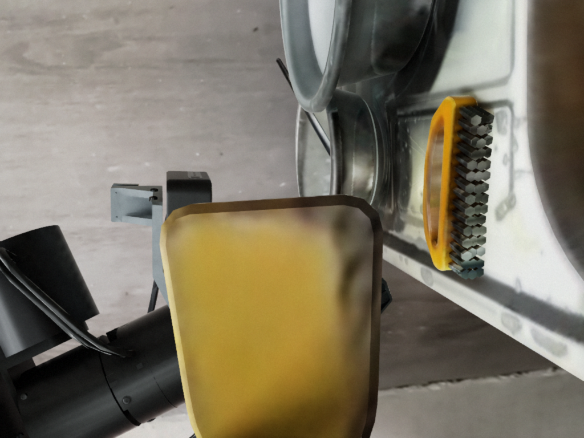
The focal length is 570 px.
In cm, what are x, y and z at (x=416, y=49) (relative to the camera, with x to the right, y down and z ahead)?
(9.5, -13.0, 43.4)

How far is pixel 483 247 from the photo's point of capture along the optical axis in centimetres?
36.3

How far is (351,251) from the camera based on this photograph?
8.5 cm

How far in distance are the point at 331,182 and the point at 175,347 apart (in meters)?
0.228

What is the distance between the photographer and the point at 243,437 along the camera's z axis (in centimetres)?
8.9

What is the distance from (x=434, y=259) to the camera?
39.9cm

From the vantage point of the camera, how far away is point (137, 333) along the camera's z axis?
317mm

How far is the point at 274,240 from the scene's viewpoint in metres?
0.086

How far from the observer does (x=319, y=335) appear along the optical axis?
8.6 centimetres

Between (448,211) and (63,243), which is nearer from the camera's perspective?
(63,243)

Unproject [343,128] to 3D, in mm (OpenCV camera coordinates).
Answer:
(45, -79, 495)

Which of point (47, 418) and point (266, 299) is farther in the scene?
point (47, 418)

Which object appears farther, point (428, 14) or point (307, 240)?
point (428, 14)

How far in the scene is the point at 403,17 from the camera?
40.1 cm

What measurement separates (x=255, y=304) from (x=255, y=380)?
12mm

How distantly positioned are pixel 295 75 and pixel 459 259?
0.251m

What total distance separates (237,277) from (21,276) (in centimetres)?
22.9

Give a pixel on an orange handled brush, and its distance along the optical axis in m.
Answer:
(456, 204), 0.366 m
